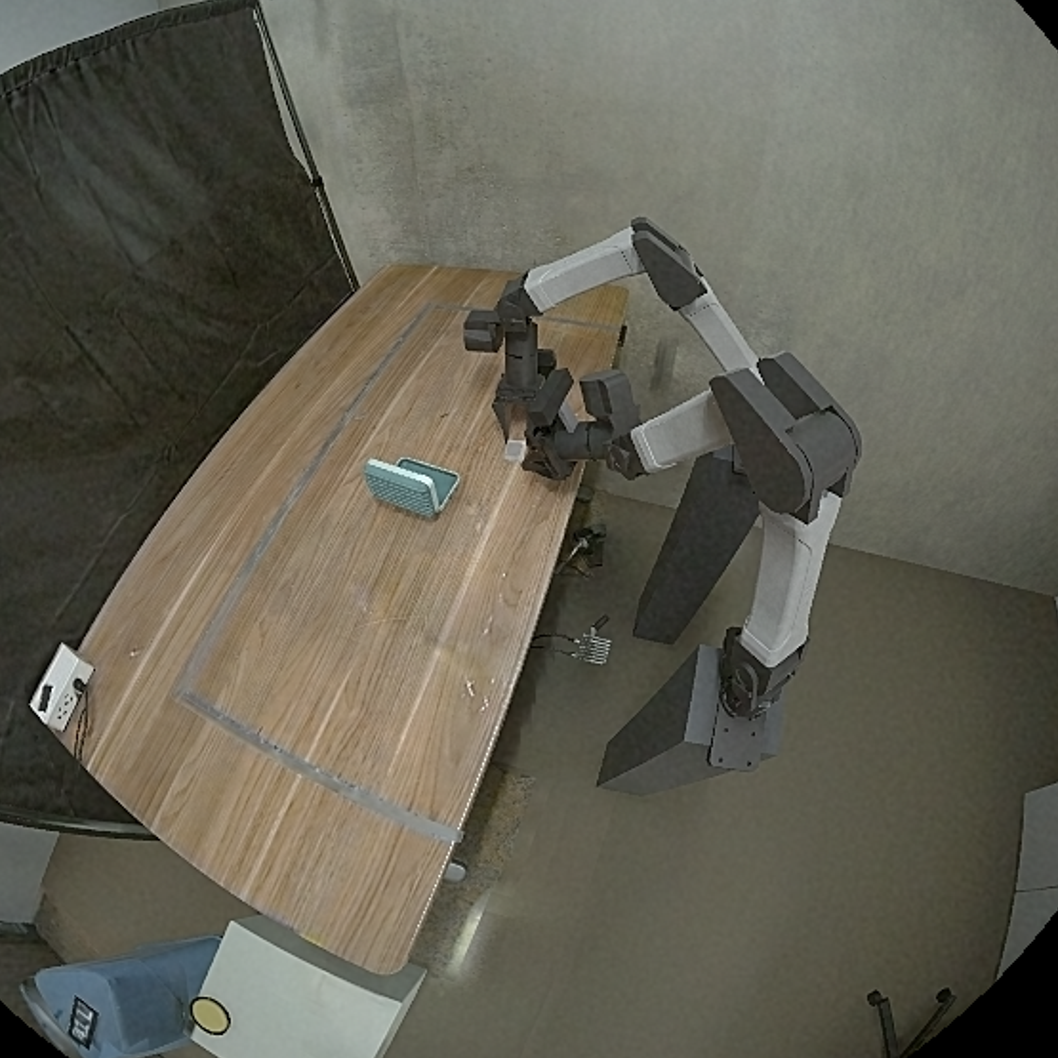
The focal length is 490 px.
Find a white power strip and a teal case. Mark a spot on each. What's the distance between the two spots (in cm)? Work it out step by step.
White power strip: pixel (63, 689), depth ≈ 54.5 cm
Teal case: pixel (405, 485), depth ≈ 70.9 cm
Offset in the image plane ≈ 67.0 cm
Depth offset = 70.9 - 54.5 = 16.4 cm
Distance = √(offset in the image plane² + depth offset²) = √(67.0² + 16.4²) = 69.0 cm
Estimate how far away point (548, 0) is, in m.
0.701
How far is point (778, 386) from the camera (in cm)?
37.0
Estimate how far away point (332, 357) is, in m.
1.092
